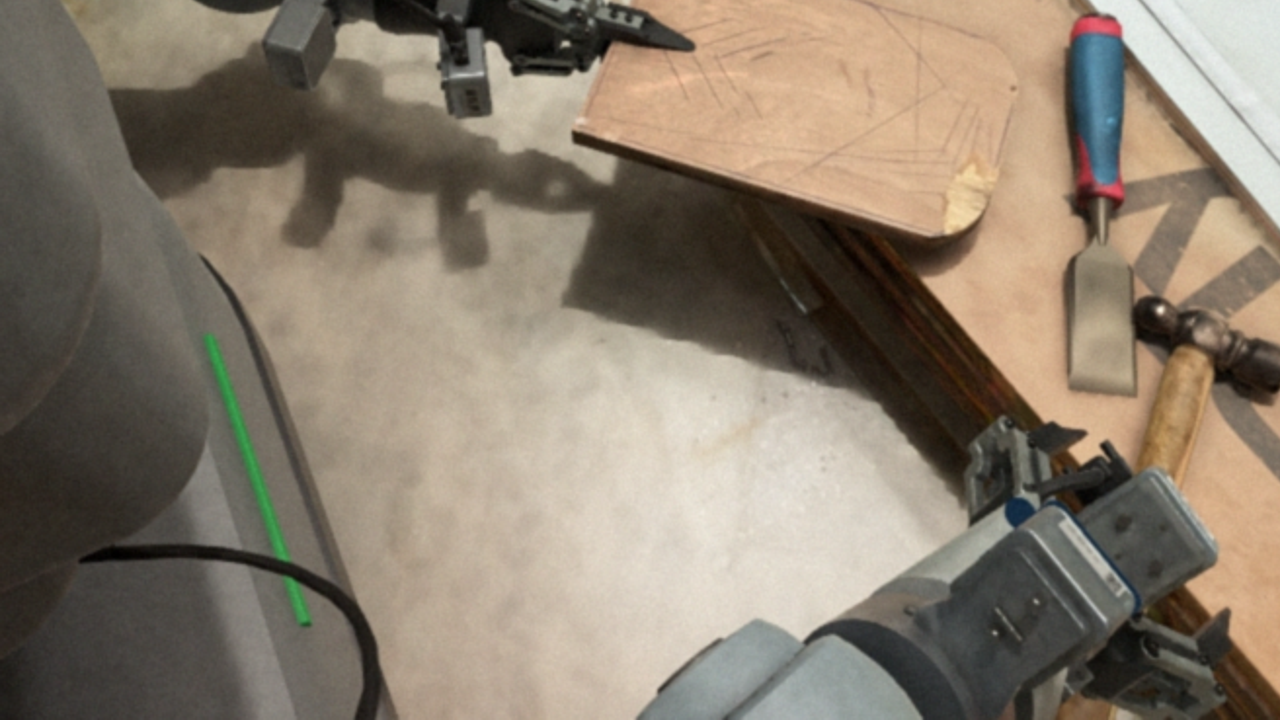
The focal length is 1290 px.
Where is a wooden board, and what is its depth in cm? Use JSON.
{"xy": [750, 125], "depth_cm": 78.6}
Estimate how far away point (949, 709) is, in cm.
41.7
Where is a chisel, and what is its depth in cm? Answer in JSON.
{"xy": [1097, 354], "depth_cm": 76.0}
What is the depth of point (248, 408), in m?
0.676
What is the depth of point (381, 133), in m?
0.964
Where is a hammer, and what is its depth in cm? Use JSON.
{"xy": [1210, 342], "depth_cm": 74.6}
